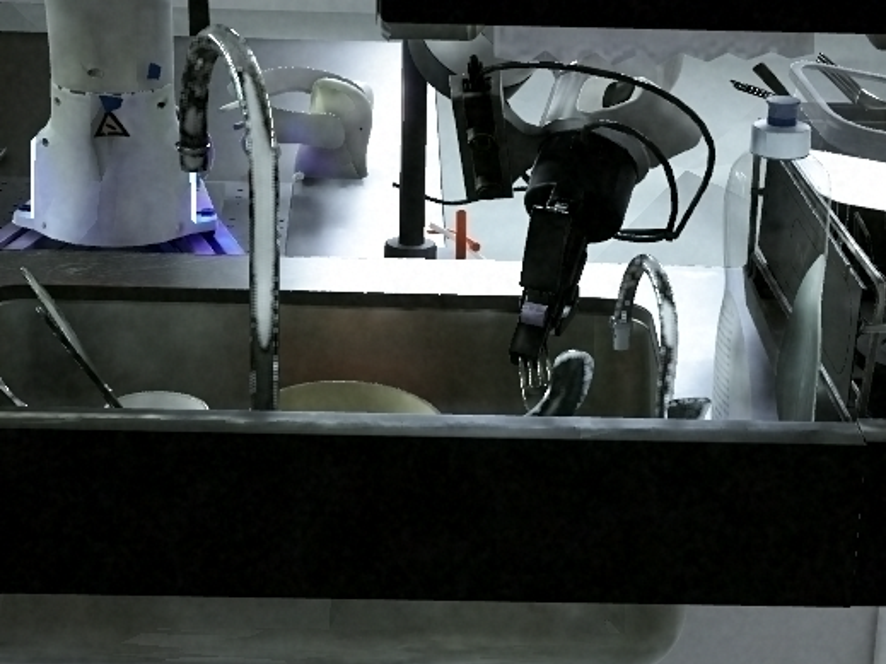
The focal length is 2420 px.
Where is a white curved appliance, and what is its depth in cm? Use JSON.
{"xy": [342, 106], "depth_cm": 256.8}
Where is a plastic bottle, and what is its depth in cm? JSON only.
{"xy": [751, 326], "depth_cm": 141.8}
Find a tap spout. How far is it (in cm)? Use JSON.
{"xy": [263, 330], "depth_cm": 143.0}
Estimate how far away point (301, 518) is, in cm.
138.3
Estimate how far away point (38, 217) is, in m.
2.206
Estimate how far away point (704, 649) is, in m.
2.102
